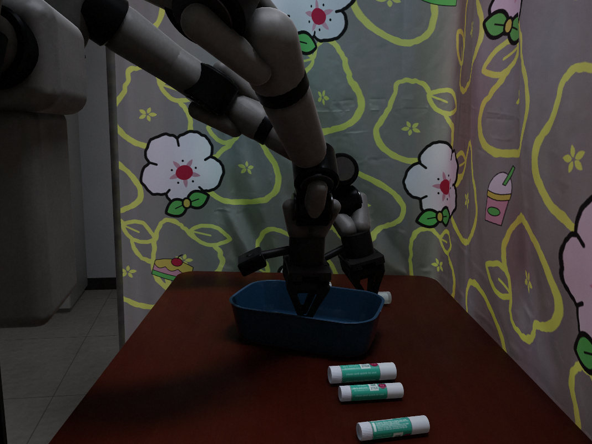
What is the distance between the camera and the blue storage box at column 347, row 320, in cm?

89 cm

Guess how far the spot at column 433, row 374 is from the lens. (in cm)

72 cm

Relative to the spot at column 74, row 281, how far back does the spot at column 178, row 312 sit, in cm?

16 cm

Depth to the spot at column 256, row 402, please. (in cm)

64 cm

